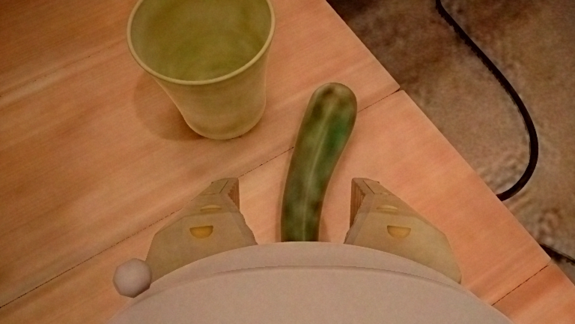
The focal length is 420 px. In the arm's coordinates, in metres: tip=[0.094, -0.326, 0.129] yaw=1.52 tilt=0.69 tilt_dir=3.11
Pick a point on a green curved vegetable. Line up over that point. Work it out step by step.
Green curved vegetable: at (330, 136)
Where the gripper would land: (294, 223)
Offset right in the picture ~ 0.022 m
Offset up in the picture ~ 0.052 m
Picture right, in the arm's axes = (cos(yaw), sin(yaw)) = (cos(1.52), sin(1.52)) = (0.051, 0.999)
Picture up, in the arm's axes = (-sin(yaw), cos(yaw)) = (-0.999, 0.051)
Move = offset right * picture right + offset up * picture up = 0.022 * (0.051, 0.999) + 0.052 * (-0.999, 0.051) = (-0.051, 0.025) m
Goal = tip + move = (0.094, -0.326) + (-0.051, 0.025) = (0.043, -0.301) m
Length of the move = sqrt((-0.051)**2 + 0.025**2) = 0.057 m
Lined up to begin with (within 0.02 m)? 0.057 >= 0.02, so no
